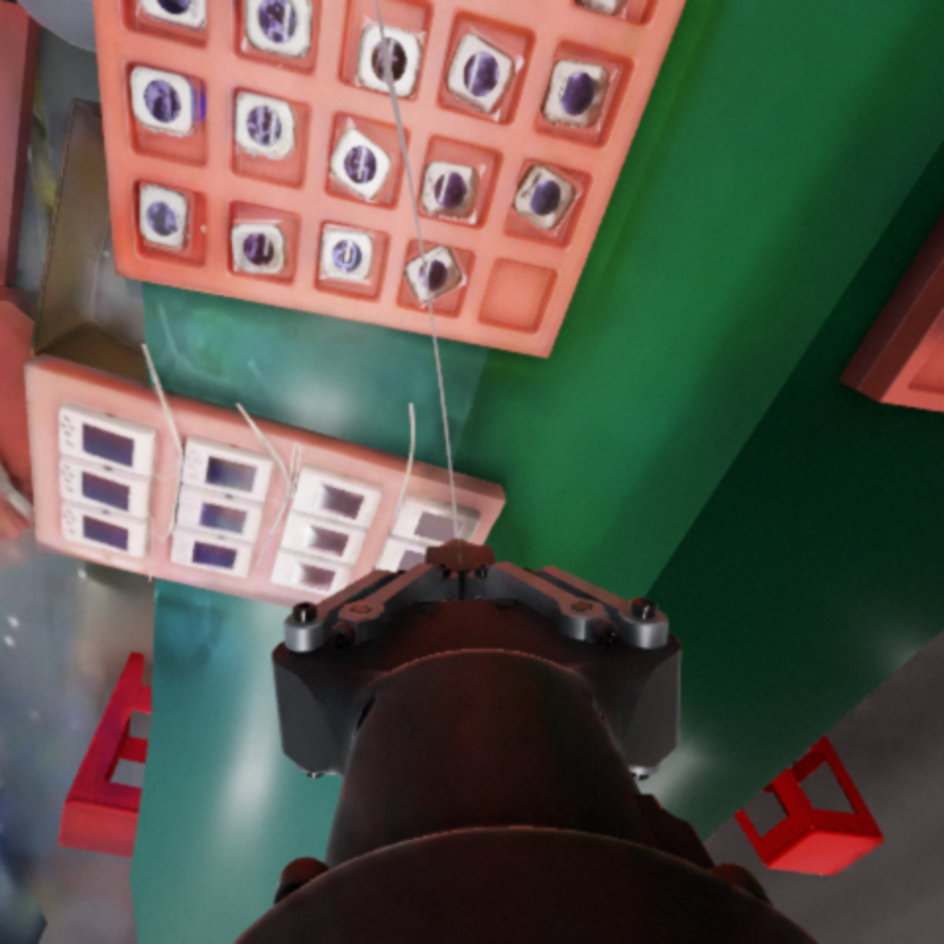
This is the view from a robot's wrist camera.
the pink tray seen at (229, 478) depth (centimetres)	53.0
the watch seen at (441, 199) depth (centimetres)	41.6
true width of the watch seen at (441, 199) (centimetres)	4.8
